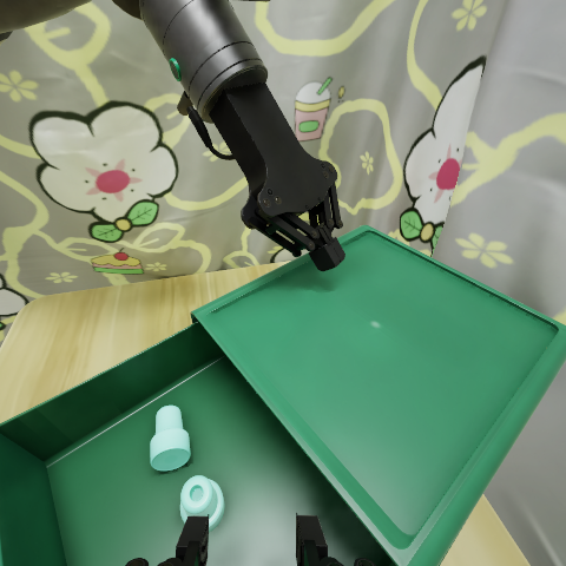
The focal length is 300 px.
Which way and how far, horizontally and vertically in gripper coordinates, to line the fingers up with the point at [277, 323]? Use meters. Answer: The in-plane displacement from the gripper axis to the point at [277, 323] amounts to 0.017 metres right and 0.083 metres up.
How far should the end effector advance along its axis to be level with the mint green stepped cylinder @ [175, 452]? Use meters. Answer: Moving straight along its axis, the tool tip reaches the level of the mint green stepped cylinder @ [175, 452] after 0.076 metres.
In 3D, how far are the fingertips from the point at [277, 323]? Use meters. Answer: From the end effector fingertips to the point at [277, 323] it is 0.122 metres.
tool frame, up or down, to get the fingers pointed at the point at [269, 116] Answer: In gripper coordinates, pointing straight at the point at [269, 116] requires the gripper to move up.
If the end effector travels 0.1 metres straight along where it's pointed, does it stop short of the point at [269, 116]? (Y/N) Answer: N.
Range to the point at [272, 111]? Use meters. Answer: Measured from the camera, the point at [272, 111] is 0.216 metres away.
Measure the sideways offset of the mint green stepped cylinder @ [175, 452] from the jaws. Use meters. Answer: Compared with the fingertips, the mint green stepped cylinder @ [175, 452] sits off to the side by 0.053 metres left.
